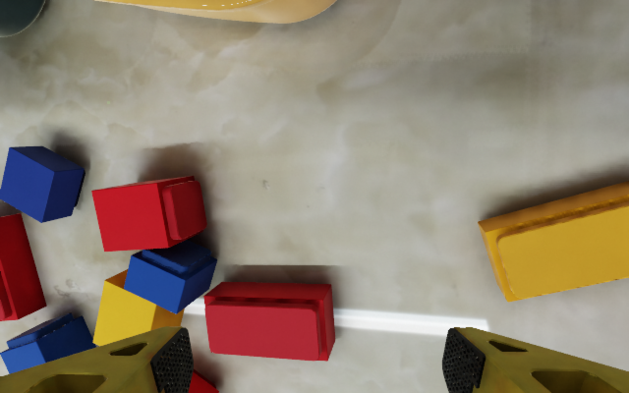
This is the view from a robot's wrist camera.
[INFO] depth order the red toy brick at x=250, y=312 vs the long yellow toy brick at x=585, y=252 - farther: The red toy brick.
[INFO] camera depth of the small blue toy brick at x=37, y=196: 205 mm.
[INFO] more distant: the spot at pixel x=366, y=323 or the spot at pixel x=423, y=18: The spot at pixel x=366, y=323.
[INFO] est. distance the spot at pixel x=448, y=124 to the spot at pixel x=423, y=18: 48 mm.
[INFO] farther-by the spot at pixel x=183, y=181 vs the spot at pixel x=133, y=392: 132 mm.
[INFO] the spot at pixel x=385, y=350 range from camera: 195 mm.
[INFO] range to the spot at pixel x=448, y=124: 170 mm.
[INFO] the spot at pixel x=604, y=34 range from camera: 150 mm.
